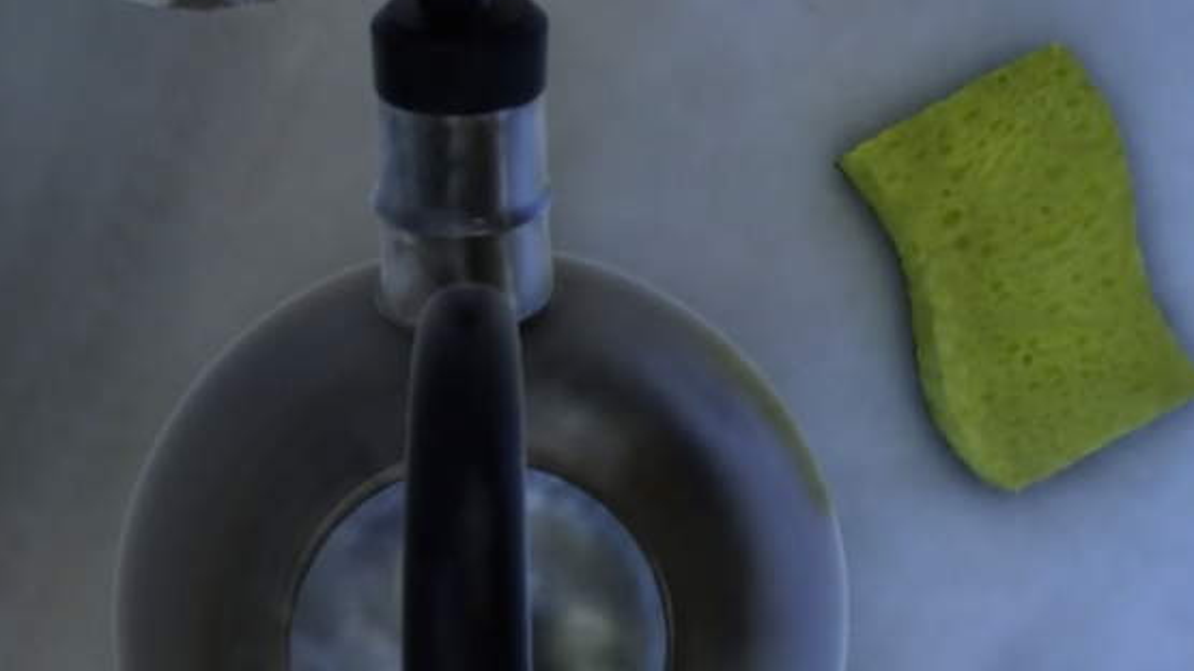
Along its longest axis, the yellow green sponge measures 115 millimetres.
